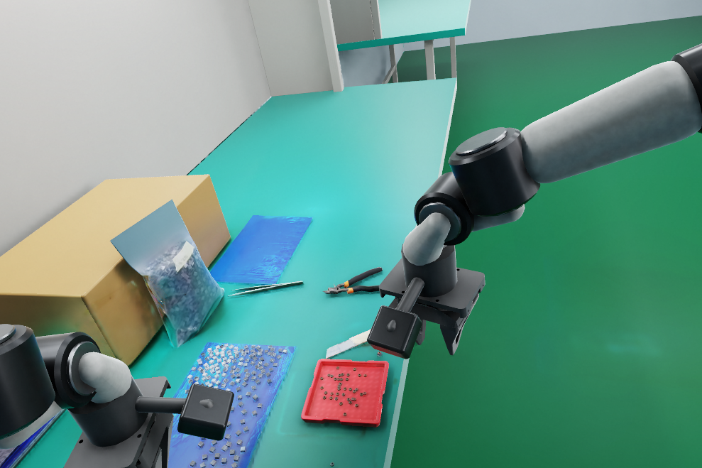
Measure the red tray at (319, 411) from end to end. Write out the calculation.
Real size ≈ 9.9 cm
Edge pixels: (308, 389), (383, 394)
Size in the image = √((383 − 308)² + (394 − 389)²) = 75 px
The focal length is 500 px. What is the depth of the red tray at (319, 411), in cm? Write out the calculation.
Depth = focal length × real size ÷ size in the image = 500 × 9.9 ÷ 75 = 66.0 cm
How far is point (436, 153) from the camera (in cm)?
122.7
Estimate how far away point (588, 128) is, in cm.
38.2
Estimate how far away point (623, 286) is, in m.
1.798
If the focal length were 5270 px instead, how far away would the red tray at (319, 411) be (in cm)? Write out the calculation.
Depth = focal length × real size ÷ size in the image = 5270 × 9.9 ÷ 75 = 695.6 cm
